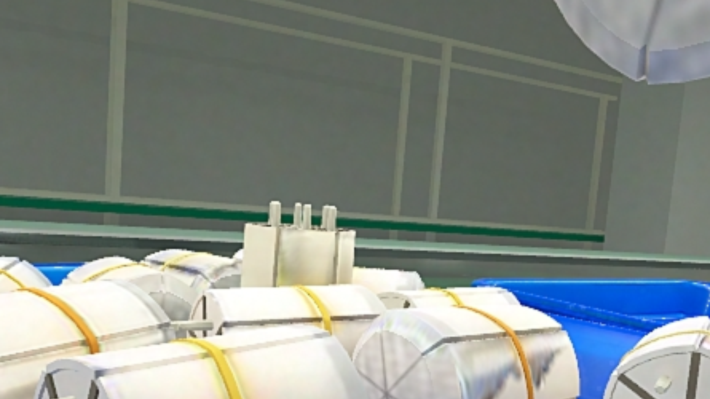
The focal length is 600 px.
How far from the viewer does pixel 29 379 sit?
116 mm

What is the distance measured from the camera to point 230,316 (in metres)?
0.156

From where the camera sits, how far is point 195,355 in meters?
0.103

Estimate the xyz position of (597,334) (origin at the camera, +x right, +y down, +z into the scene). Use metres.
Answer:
(0.096, 0.054, 0.232)

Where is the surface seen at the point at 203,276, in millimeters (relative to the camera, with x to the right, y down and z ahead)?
(-58, 31, 231)

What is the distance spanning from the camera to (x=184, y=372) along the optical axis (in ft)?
0.321

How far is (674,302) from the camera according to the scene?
46.3cm

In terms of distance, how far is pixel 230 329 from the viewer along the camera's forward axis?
153 millimetres

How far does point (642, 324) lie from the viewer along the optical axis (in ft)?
0.839

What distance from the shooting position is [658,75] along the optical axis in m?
0.091

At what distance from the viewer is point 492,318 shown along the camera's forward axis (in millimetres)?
161
